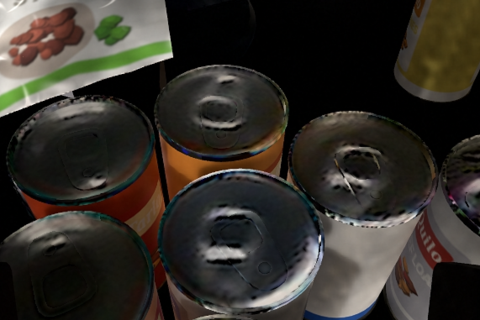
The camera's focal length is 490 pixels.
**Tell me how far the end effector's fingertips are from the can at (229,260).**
81 millimeters

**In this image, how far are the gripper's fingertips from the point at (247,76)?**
151 millimeters

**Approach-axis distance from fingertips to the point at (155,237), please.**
130 millimeters

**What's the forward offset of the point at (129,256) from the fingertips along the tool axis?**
77 millimeters

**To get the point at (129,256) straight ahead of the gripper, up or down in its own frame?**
Down

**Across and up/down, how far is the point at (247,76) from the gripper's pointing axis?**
Right: 7 millimeters and up: 22 millimeters

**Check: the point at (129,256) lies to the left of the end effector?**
Yes

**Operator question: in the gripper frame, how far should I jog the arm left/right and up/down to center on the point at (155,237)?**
Left: 32 millimeters and down: 44 millimeters

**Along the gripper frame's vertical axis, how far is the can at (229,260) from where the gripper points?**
Down: 29 millimeters

